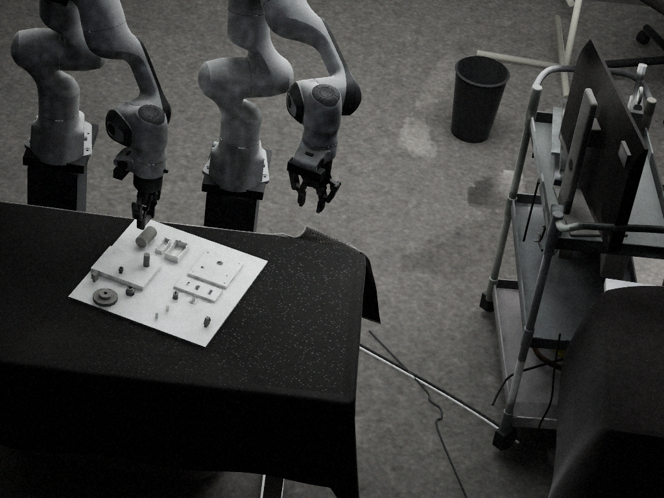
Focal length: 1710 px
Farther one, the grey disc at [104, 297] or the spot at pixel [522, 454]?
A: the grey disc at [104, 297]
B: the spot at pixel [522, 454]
B

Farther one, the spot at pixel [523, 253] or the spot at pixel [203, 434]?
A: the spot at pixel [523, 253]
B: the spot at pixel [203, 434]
A

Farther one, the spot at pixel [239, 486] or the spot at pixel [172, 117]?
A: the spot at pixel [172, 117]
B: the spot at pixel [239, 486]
A

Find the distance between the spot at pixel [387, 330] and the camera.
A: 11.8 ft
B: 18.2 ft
B

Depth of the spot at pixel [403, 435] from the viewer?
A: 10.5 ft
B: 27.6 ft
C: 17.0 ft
C

